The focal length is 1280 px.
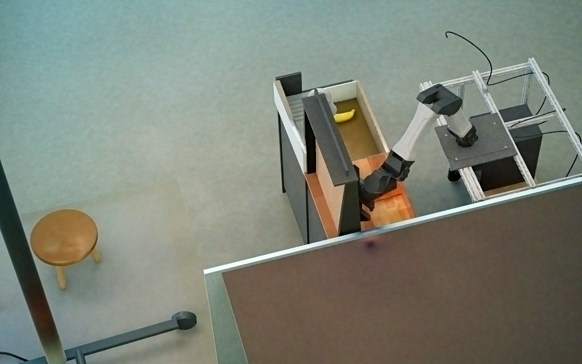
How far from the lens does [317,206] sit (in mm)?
4216

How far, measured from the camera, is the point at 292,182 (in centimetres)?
466.7

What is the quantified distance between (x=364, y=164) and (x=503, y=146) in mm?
469

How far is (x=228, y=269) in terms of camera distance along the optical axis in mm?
3871

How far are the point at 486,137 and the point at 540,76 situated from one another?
363 millimetres

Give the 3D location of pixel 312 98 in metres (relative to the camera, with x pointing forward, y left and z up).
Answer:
(4.013, -0.067, 0.263)

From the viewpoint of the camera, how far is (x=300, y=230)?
15.629 ft

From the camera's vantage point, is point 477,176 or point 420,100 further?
point 477,176

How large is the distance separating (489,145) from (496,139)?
3.4 centimetres

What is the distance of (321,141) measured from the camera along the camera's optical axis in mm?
3902

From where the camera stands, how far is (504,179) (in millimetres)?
4677

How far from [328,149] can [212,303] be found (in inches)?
23.88

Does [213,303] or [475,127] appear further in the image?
[475,127]

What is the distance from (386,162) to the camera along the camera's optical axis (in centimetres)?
401.7

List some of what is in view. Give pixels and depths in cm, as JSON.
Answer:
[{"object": "stool", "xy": [70, 230], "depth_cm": 463.0}]

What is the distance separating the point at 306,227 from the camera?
4606mm

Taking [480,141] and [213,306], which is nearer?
[213,306]

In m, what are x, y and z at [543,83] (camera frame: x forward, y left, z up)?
(4.456, -0.881, 0.344)
